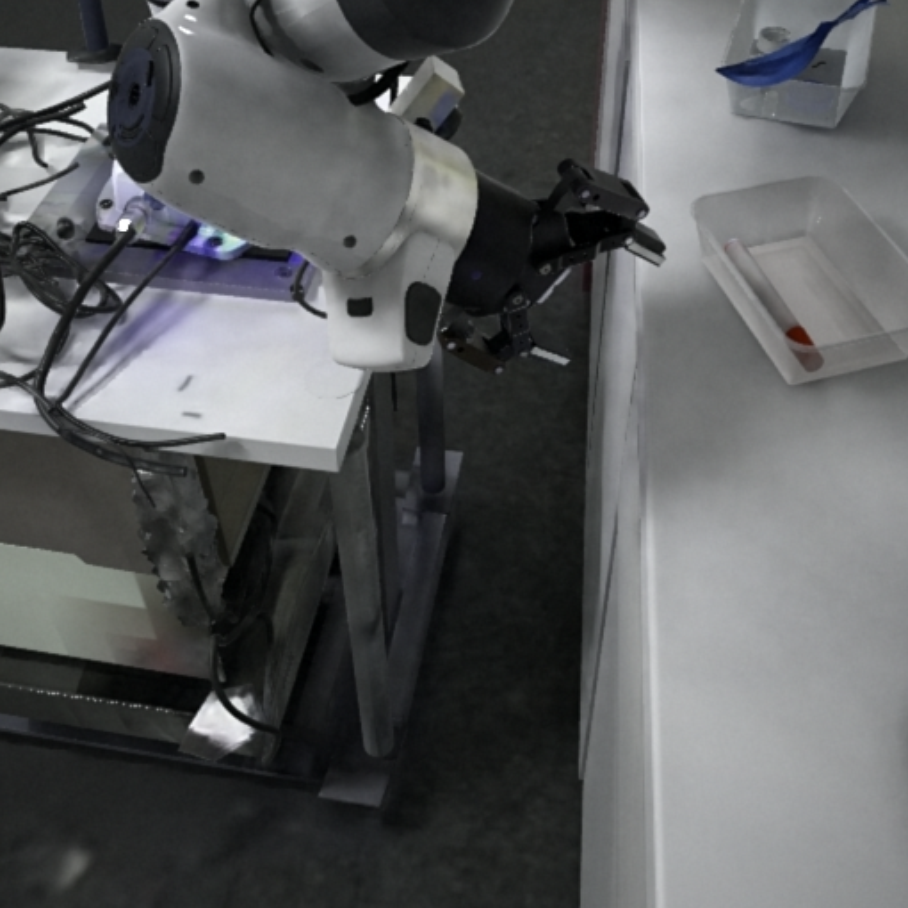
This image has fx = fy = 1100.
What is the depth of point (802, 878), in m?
0.510
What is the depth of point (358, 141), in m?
0.526
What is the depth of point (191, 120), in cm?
47.2
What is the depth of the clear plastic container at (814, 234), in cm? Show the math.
Physical span ≈ 11.7 cm
Opposite edges: (743, 318), (878, 224)
Span in the image = √((878 − 743)² + (318 − 224)²) = 165 px
Depth = focal length × physical span ÷ span in the image = 1100 × 11.7 ÷ 165 = 78.0 cm
